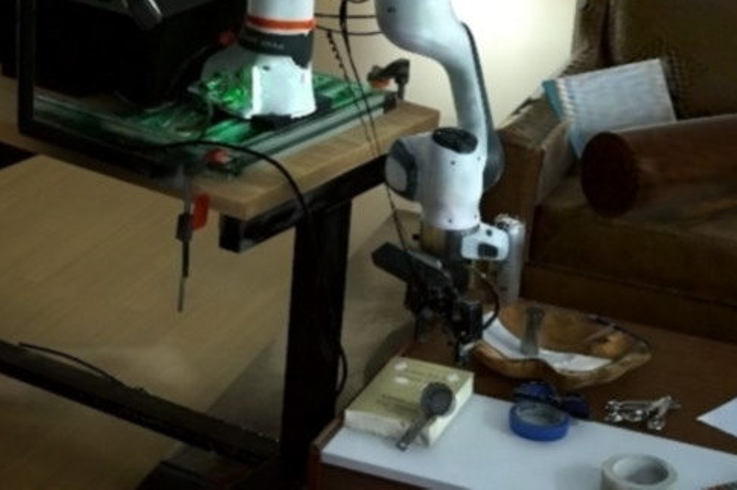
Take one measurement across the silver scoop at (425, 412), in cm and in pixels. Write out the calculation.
Actual size ≈ 10.7 cm
Opposite edges: (402, 436), (450, 388)
Size in pixels = √((450 − 402)² + (436 − 388)²) = 68 px
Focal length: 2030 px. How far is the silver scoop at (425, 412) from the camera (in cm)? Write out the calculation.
Distance from the camera = focal length × actual size ÷ size in pixels = 2030 × 10.7 ÷ 68 = 319.4 cm
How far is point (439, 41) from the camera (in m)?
2.962
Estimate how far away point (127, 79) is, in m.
3.424
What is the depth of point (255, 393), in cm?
411.9
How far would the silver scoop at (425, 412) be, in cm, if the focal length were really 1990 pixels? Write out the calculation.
Distance from the camera = focal length × actual size ÷ size in pixels = 1990 × 10.7 ÷ 68 = 313.1 cm
